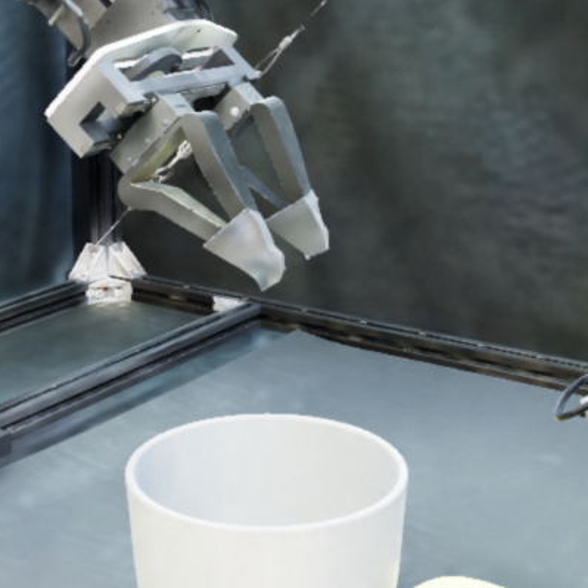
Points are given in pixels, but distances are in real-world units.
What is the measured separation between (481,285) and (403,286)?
7.4 centimetres

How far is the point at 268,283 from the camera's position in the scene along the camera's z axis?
0.629m

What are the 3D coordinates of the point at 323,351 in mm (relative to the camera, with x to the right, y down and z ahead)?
(23, 45, 1102)

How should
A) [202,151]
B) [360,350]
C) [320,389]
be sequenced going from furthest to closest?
[360,350] → [320,389] → [202,151]

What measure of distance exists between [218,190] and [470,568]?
10.93 inches

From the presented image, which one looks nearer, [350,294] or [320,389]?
[320,389]

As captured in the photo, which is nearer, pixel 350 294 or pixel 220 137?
pixel 220 137

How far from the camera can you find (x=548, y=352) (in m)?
1.062

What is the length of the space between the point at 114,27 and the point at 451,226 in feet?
1.575

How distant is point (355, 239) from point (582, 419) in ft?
0.847

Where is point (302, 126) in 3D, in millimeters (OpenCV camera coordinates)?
(7, -136, 1131)

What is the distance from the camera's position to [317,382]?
103.7 cm

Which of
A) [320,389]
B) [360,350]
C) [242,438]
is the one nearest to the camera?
[242,438]

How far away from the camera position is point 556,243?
1035mm

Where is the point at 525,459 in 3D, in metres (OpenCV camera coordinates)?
(0.149, 0.106, 0.904)

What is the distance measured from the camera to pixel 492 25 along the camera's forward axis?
3.371 ft

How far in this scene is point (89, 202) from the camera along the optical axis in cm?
126.9

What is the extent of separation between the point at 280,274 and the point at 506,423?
0.381 m

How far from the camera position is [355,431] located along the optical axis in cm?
65.8

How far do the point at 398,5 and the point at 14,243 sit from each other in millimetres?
389

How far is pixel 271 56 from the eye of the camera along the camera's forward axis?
3.723 feet

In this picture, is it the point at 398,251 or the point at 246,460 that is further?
the point at 398,251

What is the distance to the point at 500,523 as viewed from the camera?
2.673 feet
